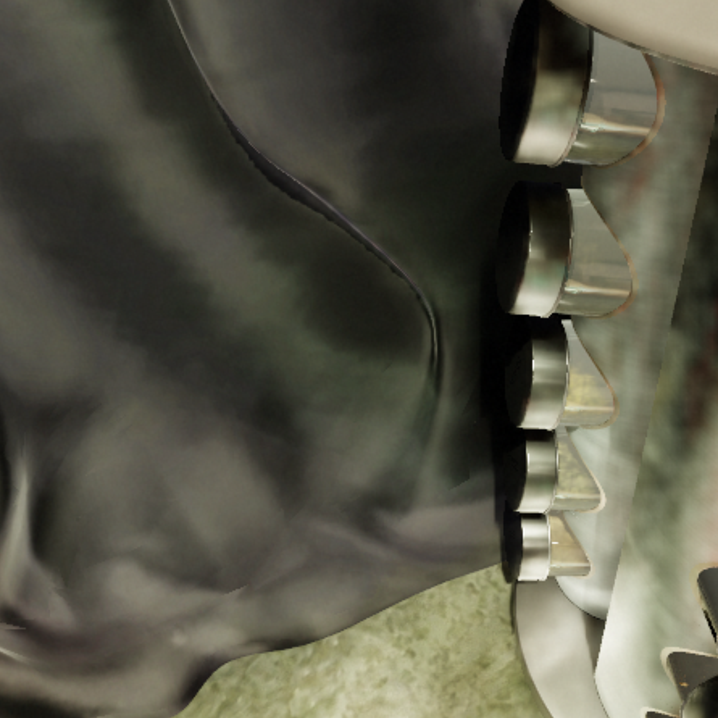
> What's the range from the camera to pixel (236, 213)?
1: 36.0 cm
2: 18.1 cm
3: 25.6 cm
1: 36.0 cm
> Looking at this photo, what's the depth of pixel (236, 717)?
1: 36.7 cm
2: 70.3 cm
1: 36.7 cm
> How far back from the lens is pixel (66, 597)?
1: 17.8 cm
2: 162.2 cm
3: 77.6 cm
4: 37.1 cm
4: 37.1 cm
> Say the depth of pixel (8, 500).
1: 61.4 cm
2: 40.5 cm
2: 40.5 cm
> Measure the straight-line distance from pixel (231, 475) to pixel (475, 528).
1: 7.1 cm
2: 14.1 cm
2: 14.1 cm
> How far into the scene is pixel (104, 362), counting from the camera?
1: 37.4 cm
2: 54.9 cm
1: 37.4 cm
